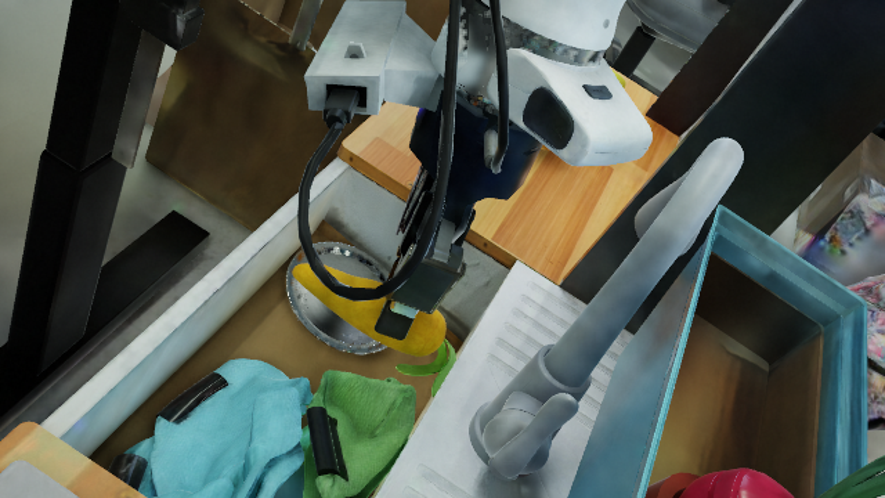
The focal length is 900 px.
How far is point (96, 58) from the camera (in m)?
0.763
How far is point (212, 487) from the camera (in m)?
0.472
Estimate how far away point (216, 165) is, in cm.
135.3
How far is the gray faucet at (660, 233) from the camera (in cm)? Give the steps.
True span ~ 15.6 cm
Edges: (550, 374), (734, 140)
Apparent span = sqrt((734 - 550)**2 + (374 - 140)**2) = 298 px
Distance from the camera = focal length * true span / apparent span = 900 * 15.6 / 298 = 47.1 cm
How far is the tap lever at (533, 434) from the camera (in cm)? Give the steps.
True span ~ 3.0 cm
Edges: (526, 412), (543, 466)
Apparent span = sqrt((543 - 526)**2 + (466 - 412)**2) = 57 px
Distance from the camera = focal length * true span / apparent span = 900 * 3.0 / 57 = 47.4 cm
